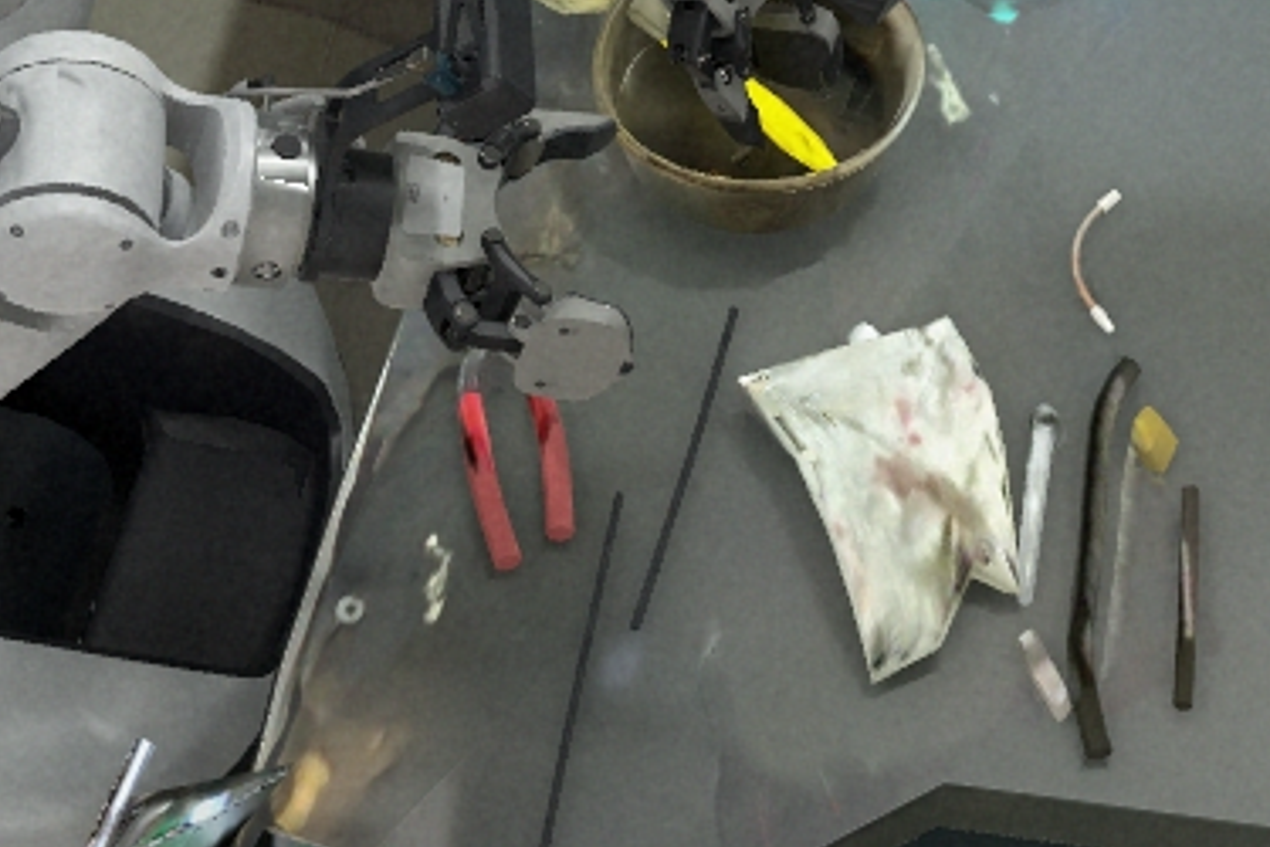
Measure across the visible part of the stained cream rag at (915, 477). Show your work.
Actual span ≈ 10.6 cm
Opposite edges: (823, 520), (1002, 437)
Span in pixels = √((1002 - 823)² + (520 - 437)²) = 197 px
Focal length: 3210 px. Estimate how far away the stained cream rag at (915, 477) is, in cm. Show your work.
Depth = focal length · actual span / span in pixels = 3210 · 10.6 / 197 = 172.7 cm
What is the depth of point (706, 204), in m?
1.723
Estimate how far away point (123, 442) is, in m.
2.525
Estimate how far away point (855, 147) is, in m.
1.794
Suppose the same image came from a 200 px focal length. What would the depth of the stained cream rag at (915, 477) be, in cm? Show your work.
Depth = focal length · actual span / span in pixels = 200 · 10.6 / 197 = 10.8 cm
